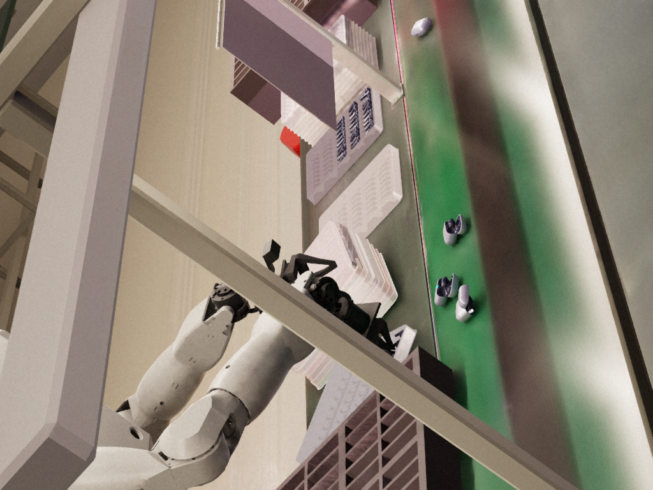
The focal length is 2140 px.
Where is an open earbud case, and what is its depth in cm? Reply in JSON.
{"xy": [460, 227], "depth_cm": 425.6}
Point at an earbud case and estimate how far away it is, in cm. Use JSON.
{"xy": [453, 286], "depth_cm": 408.6}
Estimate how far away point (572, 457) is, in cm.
334.2
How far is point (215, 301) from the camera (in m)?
4.210
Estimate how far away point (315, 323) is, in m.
2.573
